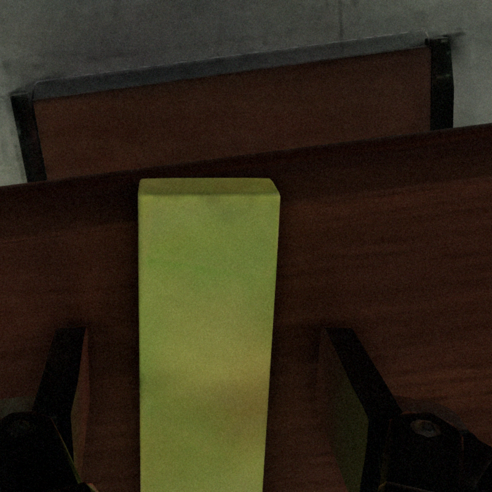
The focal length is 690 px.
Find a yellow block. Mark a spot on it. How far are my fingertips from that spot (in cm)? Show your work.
Where the fingertips would meet: at (202, 356), depth ≈ 16.6 cm
Yellow block: at (197, 402), depth ≈ 15.6 cm
Forward = object depth - fingertip depth = 15.6 - 16.6 = -1.0 cm
Right of the fingertips ≈ -0.2 cm
Down from the fingertips ≈ 0.9 cm
Total distance = √(forward² + right² + down²) = √((-1.0)² + (-0.2)² + 0.9²) = 1.4 cm
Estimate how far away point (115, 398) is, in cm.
17.3
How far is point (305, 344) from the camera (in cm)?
16.8
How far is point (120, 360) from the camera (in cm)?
16.9
